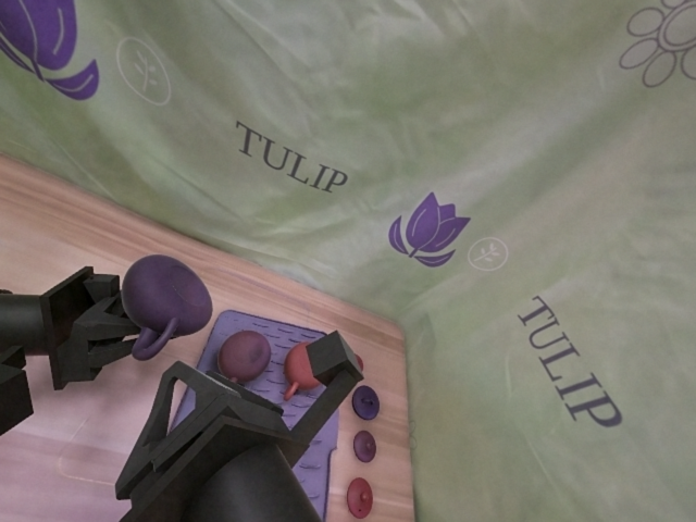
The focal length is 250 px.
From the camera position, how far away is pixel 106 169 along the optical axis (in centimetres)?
42.6

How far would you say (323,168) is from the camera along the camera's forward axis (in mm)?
390

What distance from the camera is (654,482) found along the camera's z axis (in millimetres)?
219

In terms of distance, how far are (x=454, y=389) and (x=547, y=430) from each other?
0.156 m

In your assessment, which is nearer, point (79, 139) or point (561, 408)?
point (561, 408)

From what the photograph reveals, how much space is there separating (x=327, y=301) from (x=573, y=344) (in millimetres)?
443

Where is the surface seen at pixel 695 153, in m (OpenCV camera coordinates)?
(0.424, -0.131, 0.300)

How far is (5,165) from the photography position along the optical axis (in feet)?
1.459

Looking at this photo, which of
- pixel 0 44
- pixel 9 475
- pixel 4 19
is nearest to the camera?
pixel 9 475

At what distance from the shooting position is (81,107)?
13.72 inches

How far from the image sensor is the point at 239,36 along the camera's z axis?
27.3cm

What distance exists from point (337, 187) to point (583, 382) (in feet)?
1.392

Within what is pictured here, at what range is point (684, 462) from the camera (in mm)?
209

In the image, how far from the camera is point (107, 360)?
0.240 meters

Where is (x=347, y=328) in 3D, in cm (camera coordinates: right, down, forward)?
(-0.1, 16.0, 57.8)

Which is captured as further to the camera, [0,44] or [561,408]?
[0,44]

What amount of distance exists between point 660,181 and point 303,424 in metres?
0.507

